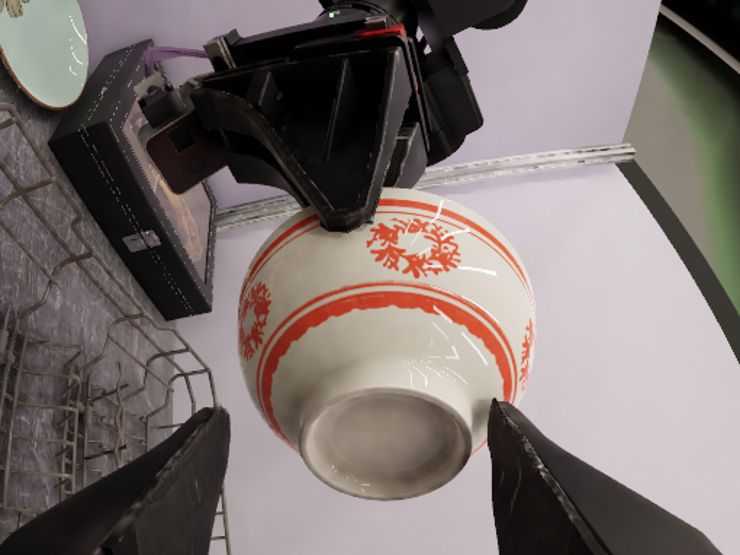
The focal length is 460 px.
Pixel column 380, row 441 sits 12.9 centimetres from the camera.
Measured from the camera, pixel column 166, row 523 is 8.3 centimetres away.
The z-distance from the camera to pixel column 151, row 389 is 55.4 centimetres.
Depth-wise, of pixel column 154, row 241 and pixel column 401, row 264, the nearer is pixel column 401, row 264.
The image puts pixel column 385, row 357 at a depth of 12.1 centimetres.
